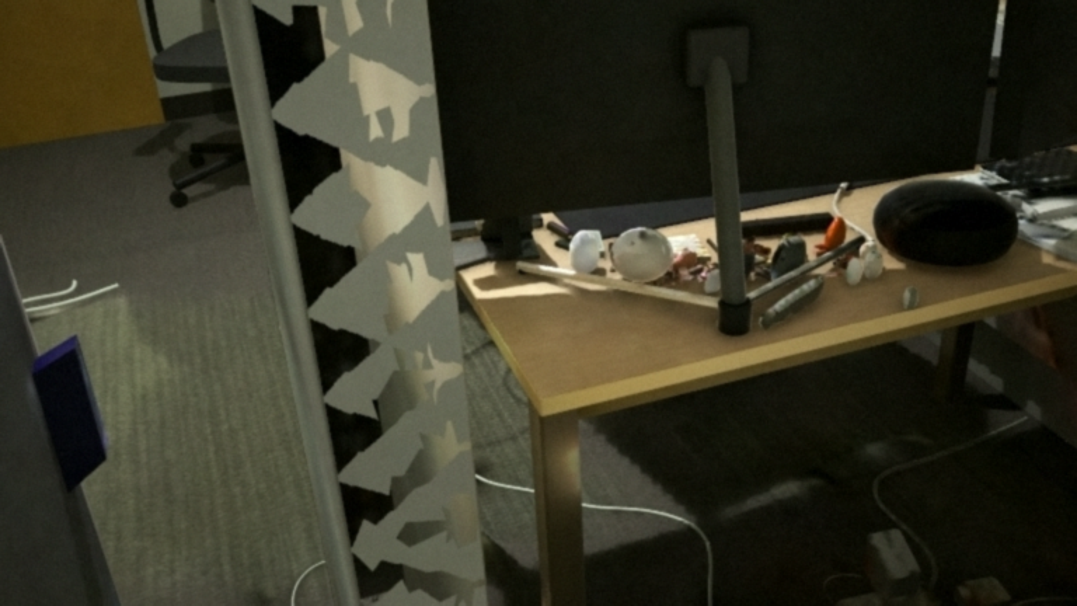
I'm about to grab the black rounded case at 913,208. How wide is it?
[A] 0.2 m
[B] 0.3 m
A
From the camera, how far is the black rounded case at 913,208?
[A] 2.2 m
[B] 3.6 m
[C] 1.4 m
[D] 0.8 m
C
